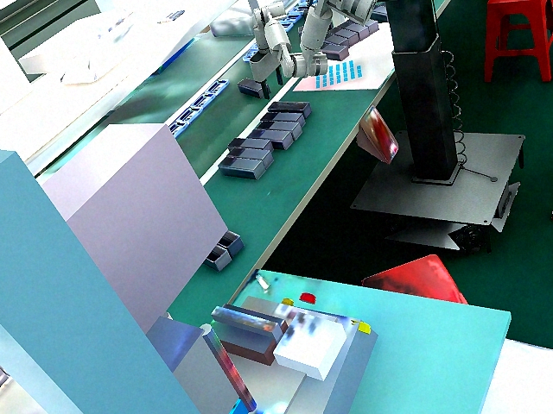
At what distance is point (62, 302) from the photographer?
2.205ft

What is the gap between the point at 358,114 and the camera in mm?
2055

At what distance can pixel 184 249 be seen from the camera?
1.08m

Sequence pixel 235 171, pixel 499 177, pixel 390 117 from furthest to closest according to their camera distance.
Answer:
pixel 390 117
pixel 499 177
pixel 235 171

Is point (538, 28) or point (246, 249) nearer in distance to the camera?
point (246, 249)

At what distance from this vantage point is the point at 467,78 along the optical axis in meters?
3.45

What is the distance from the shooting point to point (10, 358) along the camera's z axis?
70.9 centimetres

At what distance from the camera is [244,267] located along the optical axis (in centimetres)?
161.1

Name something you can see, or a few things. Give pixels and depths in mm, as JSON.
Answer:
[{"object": "white sheet", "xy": [381, 50], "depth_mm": 2383}, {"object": "stool", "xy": [495, 14], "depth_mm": 3110}]

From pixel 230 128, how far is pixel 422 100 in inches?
29.38

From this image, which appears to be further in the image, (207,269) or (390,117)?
(390,117)

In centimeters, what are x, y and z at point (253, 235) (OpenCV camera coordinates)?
(-6.8, 8.6, 170.7)

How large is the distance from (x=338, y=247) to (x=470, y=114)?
115.9 cm

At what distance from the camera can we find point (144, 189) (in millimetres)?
982

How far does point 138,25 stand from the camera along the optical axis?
1.87 metres

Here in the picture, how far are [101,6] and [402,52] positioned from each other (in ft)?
3.69

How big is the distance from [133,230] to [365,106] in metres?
1.31

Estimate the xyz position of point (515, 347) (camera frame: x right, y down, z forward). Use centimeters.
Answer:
(64.8, 38.1, 156.2)
